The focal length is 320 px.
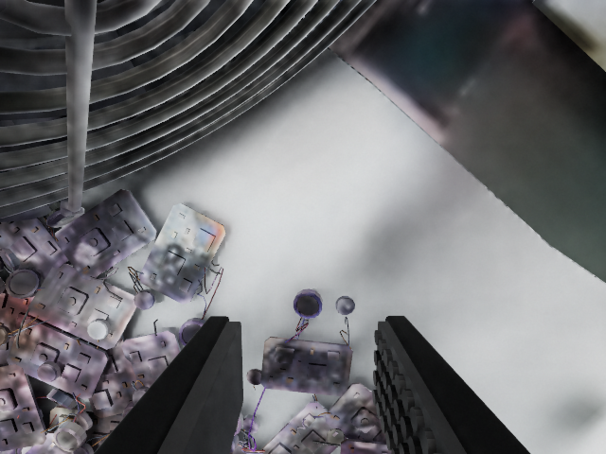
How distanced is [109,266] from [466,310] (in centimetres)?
9.9

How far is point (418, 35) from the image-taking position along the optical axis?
0.08 m

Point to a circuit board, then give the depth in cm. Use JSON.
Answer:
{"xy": [302, 358], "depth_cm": 9.0}

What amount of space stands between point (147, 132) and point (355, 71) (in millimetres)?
53

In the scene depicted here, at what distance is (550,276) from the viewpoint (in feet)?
0.29

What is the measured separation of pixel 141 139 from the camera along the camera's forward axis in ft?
0.21

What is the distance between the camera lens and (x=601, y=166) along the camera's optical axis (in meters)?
0.09

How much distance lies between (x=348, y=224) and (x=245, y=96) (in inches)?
1.63

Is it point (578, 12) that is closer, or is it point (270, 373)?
point (578, 12)

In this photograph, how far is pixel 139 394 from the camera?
8.4 cm

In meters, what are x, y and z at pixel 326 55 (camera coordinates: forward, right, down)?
(0.082, 0.006, -0.044)

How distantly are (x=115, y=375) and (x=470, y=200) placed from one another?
4.32 inches

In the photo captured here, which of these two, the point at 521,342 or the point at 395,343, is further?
the point at 521,342

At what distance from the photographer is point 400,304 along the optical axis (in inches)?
3.58

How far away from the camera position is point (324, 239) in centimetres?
8.9

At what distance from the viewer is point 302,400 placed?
0.10 m

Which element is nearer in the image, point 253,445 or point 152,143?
point 152,143

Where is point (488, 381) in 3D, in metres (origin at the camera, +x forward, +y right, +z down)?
(0.094, 0.054, 0.045)
